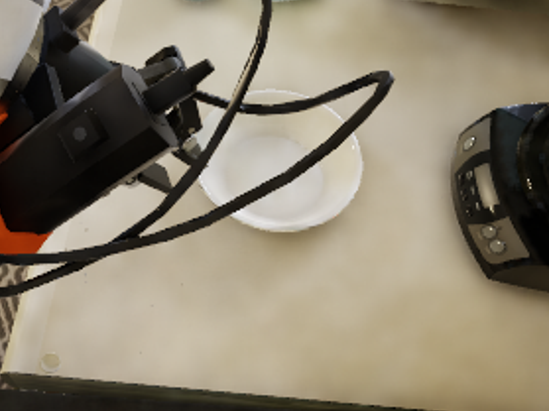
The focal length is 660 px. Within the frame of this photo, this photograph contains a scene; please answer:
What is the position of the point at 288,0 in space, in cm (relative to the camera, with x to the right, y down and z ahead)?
(1.3, -20.9, 67.5)

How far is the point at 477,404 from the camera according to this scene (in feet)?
1.584

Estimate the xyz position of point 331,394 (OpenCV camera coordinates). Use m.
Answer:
(0.040, 0.133, 0.474)

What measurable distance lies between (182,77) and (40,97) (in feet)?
0.256

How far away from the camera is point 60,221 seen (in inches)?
11.78

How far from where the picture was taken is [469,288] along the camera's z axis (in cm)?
53.0

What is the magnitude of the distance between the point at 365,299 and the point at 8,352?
0.867 feet

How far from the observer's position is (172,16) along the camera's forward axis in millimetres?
646

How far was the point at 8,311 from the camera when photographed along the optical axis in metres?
1.393

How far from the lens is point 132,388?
46.9 cm

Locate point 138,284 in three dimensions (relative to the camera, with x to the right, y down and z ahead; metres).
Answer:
(-0.103, 0.059, 0.499)

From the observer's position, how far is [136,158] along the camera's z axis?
0.283 metres

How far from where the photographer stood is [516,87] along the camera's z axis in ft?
2.123

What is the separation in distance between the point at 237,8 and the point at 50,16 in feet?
1.163

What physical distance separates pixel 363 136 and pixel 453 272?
0.472 ft

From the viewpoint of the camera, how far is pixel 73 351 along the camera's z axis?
1.532 feet

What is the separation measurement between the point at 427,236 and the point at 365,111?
1.041 ft
